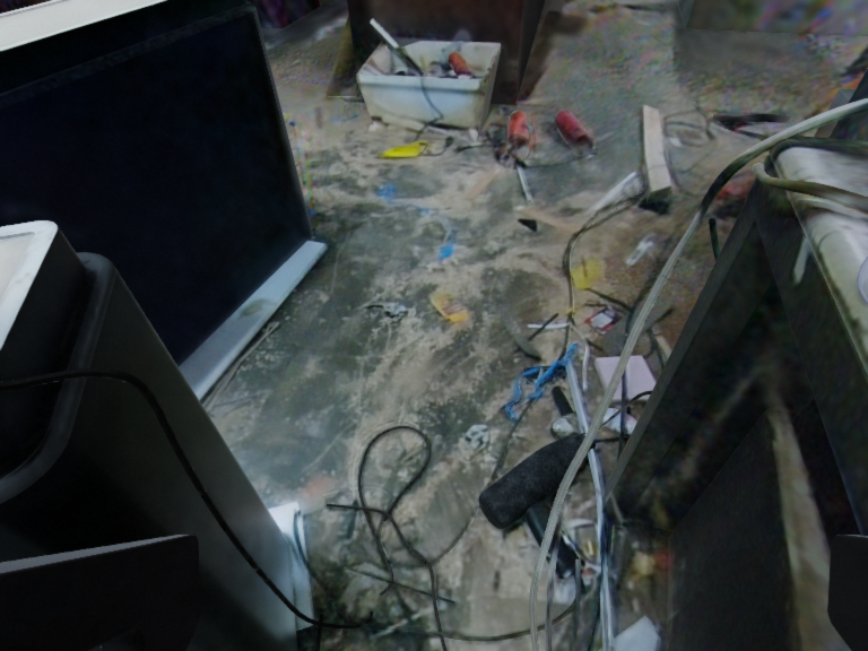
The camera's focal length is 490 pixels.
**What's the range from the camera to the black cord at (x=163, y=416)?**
Roughly 35.5 centimeters from the viewpoint.

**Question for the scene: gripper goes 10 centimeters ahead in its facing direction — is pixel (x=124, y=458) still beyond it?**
Yes.

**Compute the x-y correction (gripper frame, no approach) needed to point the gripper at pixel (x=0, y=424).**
In the gripper's own frame, pointing the fingers straight at pixel (x=0, y=424) calls for a shift of 26.6 centimeters left and 3.1 centimeters down.

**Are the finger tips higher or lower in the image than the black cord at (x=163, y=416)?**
In the image, the finger tips appear lower than the black cord at (x=163, y=416).

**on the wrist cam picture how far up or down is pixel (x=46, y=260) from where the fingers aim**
7.1 centimeters up in the tool frame.

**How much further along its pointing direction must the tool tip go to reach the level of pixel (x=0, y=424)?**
Pixel (x=0, y=424) is 20.5 centimeters ahead.

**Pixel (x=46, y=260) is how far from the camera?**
Pixel (x=46, y=260) sits about 36.5 centimeters away.

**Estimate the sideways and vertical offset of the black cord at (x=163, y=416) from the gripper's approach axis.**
Move the gripper 21.1 centimeters left and 4.4 centimeters down.

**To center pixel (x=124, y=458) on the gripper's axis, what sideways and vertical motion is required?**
Aligning the claw with pixel (x=124, y=458) in the gripper's own frame takes 25.1 centimeters left and 8.1 centimeters down.

